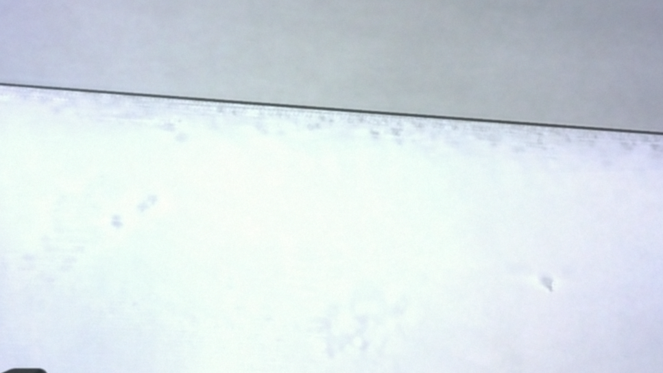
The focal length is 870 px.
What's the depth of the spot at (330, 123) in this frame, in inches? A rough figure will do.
16 inches
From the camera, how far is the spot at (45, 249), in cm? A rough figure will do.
37 centimetres
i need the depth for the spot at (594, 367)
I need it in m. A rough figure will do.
0.36 metres
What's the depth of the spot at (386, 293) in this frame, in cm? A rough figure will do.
37 centimetres
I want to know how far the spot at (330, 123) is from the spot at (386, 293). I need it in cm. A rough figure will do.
9 centimetres
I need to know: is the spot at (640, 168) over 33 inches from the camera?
No
